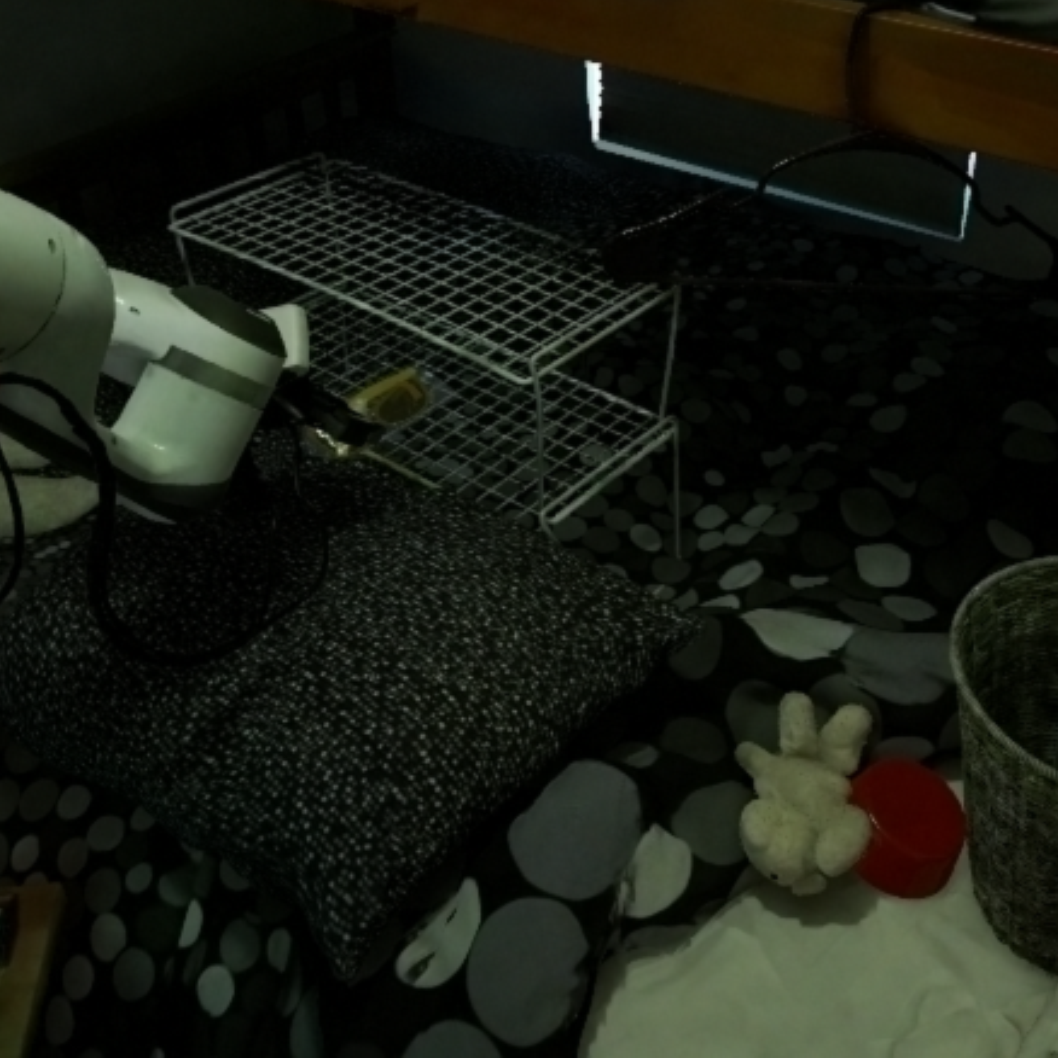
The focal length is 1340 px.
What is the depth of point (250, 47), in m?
2.583
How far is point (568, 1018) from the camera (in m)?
1.050
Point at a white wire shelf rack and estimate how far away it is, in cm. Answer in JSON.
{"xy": [624, 452], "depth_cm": 146.9}
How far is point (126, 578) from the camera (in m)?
1.256
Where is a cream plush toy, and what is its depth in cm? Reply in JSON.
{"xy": [803, 805], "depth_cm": 119.1}
